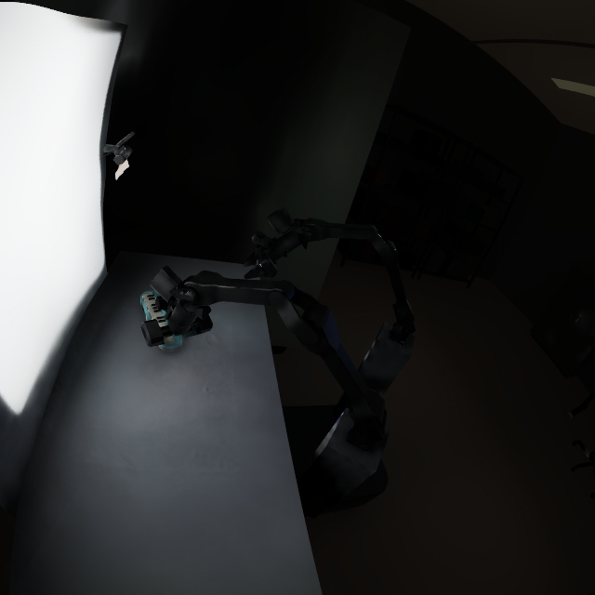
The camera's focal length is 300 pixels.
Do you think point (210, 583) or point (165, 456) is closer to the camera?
Point (210, 583).
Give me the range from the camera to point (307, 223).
Approximately 0.864 m.
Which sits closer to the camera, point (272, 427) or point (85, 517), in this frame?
Point (85, 517).
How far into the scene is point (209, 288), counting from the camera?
Approximately 0.570 m.
